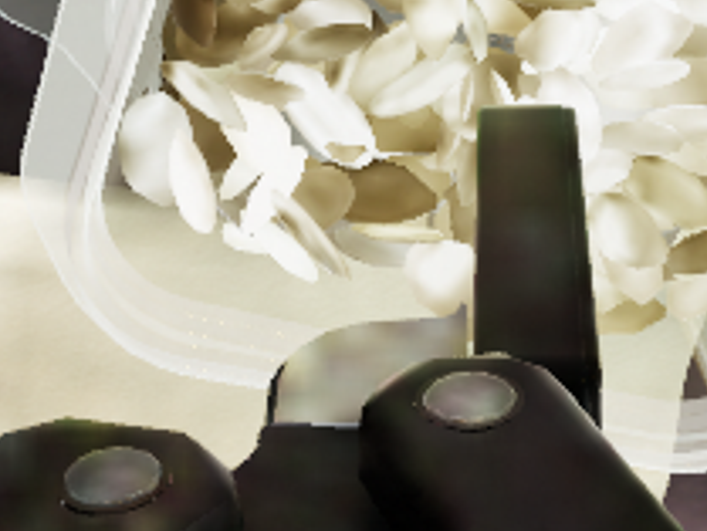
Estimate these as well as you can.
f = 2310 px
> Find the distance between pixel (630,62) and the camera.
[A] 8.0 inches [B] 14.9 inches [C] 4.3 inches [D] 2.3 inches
[B] 14.9 inches
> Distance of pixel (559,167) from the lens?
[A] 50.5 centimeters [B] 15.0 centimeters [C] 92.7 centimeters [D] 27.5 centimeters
[B] 15.0 centimeters
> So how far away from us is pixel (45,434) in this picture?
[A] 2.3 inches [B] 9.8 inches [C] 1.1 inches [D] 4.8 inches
[D] 4.8 inches
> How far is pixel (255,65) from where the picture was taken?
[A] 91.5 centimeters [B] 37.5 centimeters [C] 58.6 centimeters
[B] 37.5 centimeters
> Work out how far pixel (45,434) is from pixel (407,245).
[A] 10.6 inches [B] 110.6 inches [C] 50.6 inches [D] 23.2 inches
[A] 10.6 inches
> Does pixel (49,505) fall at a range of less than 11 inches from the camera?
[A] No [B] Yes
[B] Yes
